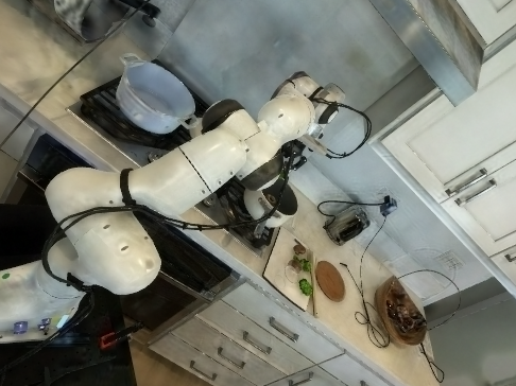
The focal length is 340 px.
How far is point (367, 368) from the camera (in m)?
1.453
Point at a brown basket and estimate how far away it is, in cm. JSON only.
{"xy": [394, 292], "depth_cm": 181.1}
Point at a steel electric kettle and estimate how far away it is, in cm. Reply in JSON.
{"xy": [355, 220], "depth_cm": 160.0}
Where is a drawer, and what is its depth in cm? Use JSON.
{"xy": [233, 381], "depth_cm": 167.2}
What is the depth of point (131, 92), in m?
1.026
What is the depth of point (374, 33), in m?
1.276
